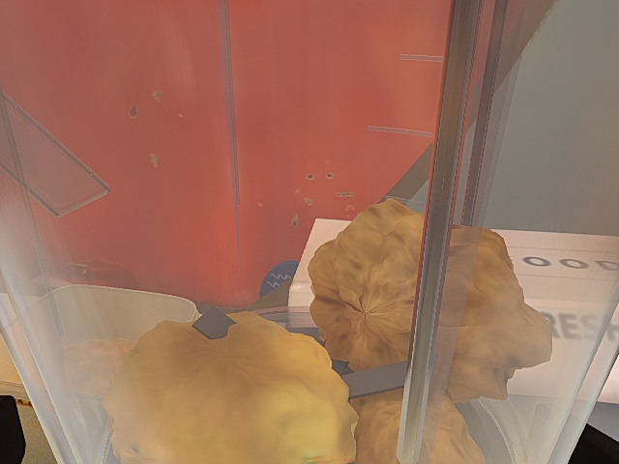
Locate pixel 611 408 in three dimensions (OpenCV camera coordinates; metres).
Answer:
(0.176, 0.103, 0.317)

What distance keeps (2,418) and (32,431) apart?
224 mm

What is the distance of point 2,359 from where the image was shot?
1.051ft

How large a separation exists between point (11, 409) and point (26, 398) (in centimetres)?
20.1

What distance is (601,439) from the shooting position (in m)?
0.088

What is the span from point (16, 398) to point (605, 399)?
30.6 cm

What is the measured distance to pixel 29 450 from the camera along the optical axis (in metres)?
0.295

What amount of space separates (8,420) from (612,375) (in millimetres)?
288

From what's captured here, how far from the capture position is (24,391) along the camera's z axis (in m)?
0.273

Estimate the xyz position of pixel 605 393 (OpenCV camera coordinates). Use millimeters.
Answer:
(156, 85, 286)

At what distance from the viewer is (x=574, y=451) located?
0.091 meters

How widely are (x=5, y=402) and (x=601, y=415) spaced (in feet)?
1.072

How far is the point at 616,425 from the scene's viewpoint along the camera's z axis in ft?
1.055

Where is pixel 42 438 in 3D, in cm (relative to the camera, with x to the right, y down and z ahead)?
(-14.4, 11.1, 28.8)

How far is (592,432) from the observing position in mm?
91

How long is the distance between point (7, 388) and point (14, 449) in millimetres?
203

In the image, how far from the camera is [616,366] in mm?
287

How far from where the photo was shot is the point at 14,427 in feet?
0.334
